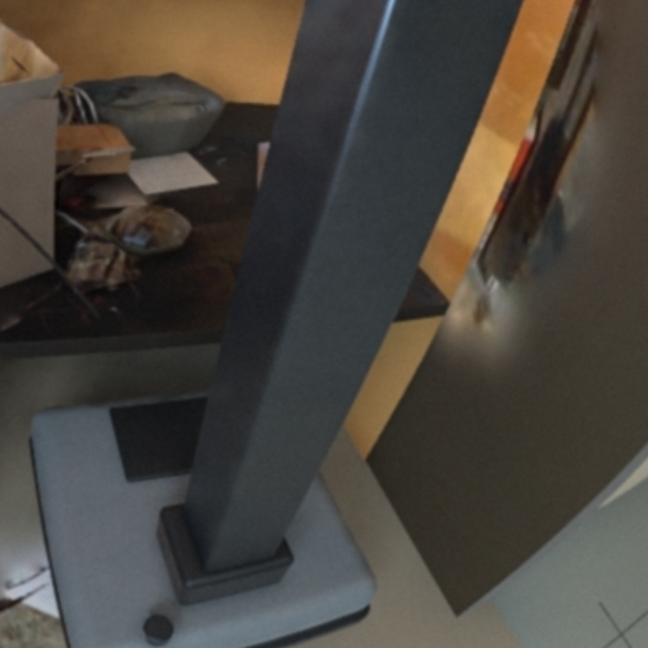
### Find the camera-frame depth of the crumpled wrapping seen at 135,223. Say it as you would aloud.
thirty-three inches

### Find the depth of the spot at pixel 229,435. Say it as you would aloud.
twenty-two inches

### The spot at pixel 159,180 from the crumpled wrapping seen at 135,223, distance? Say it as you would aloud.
nine inches

